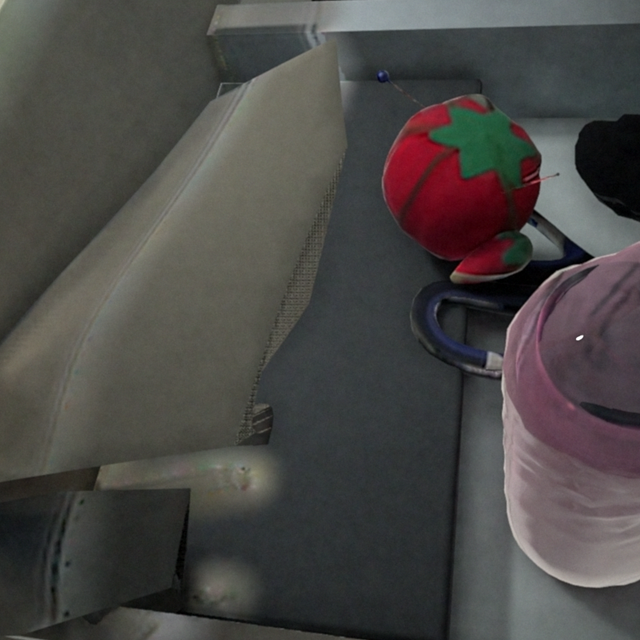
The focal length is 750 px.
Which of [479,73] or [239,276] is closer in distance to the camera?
[239,276]

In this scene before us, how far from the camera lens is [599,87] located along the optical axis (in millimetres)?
288

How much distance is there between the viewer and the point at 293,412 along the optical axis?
0.229 meters

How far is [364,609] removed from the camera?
19.6 centimetres

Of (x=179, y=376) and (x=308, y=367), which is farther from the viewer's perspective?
(x=308, y=367)

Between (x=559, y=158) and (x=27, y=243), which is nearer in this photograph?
(x=27, y=243)

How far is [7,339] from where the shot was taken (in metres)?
0.182

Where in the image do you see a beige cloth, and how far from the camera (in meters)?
(208,249), 0.180 meters

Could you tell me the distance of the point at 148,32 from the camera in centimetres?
25.1

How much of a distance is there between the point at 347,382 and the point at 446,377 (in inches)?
1.18

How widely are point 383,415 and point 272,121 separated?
9.2cm

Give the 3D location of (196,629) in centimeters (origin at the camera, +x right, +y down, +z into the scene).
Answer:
(-2.9, 7.4, 18.2)

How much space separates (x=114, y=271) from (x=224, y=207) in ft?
0.104

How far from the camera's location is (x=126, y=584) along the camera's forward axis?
15.3 cm

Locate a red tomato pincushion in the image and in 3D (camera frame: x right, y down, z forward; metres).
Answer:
[456, 193], at (0.038, -0.036, 0.211)

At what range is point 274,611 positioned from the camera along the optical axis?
0.656ft

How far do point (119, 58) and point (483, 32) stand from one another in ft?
0.434

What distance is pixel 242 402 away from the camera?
15.6 cm

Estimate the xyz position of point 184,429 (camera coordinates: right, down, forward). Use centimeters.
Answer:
(-2.8, 2.2, 15.4)
